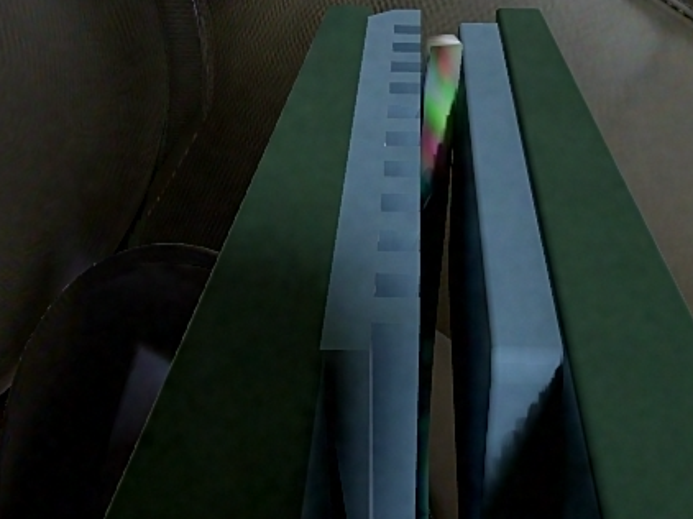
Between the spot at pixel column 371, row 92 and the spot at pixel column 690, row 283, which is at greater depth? spot at pixel column 690, row 283
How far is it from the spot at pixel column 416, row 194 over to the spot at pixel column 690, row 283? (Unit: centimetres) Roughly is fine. 25
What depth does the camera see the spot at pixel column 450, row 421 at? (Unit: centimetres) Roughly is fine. 27
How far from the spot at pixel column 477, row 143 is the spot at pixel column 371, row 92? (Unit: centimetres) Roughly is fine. 1
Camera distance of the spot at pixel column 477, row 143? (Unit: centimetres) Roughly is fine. 6
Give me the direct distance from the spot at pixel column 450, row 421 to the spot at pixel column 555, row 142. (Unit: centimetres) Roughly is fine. 22
